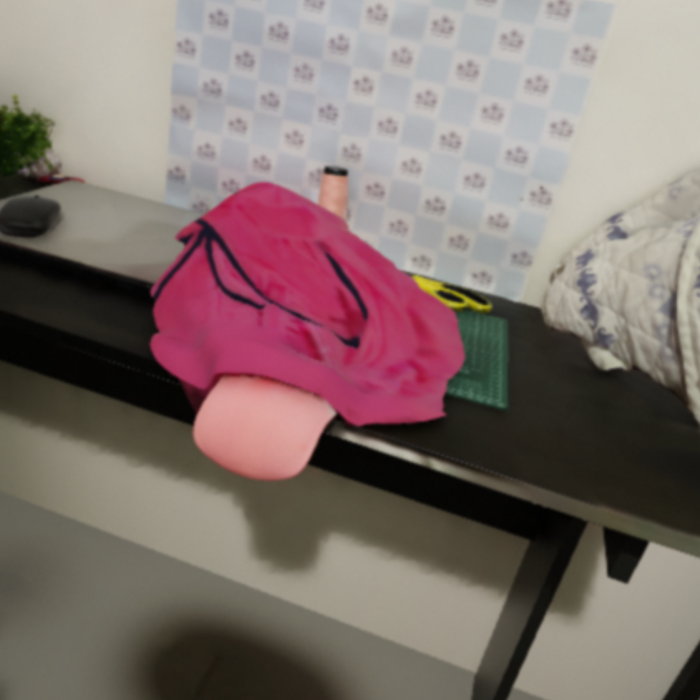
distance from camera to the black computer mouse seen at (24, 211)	725 mm
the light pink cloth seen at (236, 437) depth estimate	500 mm
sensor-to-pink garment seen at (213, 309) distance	588 mm
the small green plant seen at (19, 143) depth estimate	896 mm
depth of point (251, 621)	1210 mm
